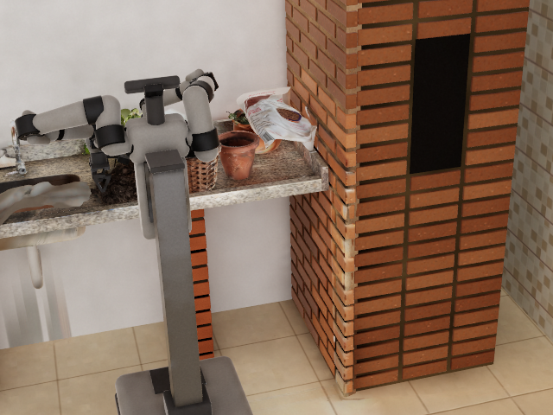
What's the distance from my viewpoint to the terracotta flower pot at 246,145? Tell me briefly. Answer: That's 3.51 metres.
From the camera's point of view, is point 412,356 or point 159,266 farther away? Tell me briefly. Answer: Point 412,356 is more distant.
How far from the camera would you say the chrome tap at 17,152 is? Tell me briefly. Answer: Somewhere near 3.65 metres.
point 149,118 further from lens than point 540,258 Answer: No.
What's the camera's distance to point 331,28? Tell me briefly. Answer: Depth: 3.25 metres.
